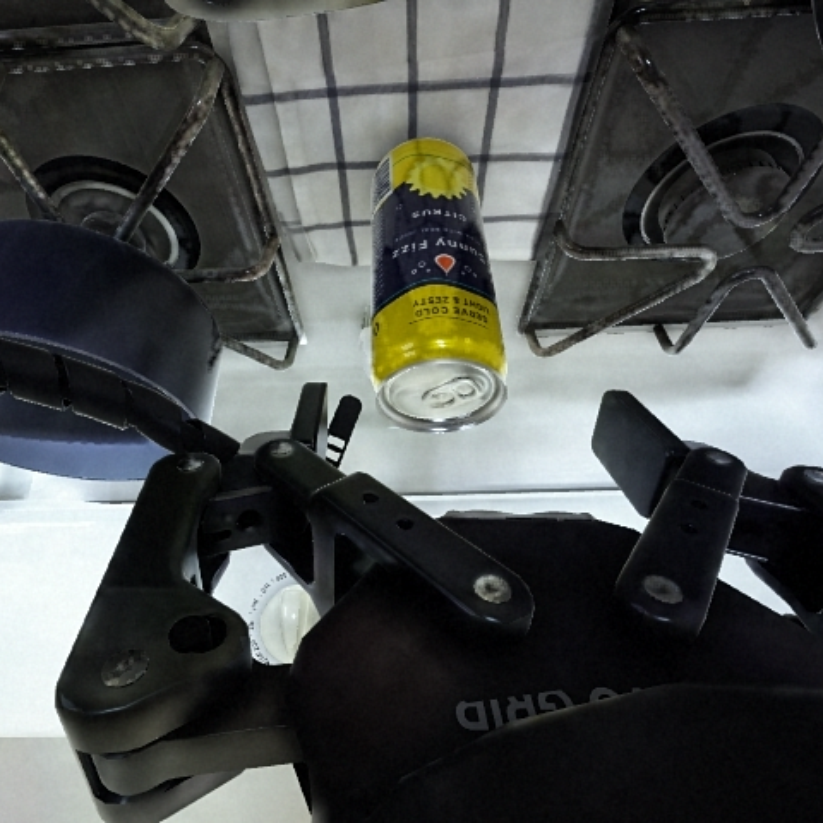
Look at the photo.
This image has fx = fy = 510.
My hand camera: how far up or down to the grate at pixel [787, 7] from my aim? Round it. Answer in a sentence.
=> It's 13 cm up.
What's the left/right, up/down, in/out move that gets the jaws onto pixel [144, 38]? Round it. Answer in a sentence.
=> The move is 11 cm to the left, 11 cm up and 9 cm forward.
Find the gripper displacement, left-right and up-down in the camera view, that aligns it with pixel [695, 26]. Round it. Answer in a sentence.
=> You'd go 13 cm to the right and 12 cm up.
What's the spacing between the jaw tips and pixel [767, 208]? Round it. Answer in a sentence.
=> I'd put it at 23 cm.
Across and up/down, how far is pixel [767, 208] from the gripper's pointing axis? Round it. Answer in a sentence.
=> In the gripper's own frame, pointing the fingers straight at pixel [767, 208] calls for a shift of 19 cm to the right and 4 cm up.
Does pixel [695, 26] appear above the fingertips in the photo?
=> Yes.
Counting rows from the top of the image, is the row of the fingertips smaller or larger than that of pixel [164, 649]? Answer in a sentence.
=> The row number is smaller for the fingertips.
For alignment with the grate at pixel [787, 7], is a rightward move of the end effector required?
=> Yes.
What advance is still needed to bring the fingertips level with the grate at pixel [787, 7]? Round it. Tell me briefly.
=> Approx. 11 cm.
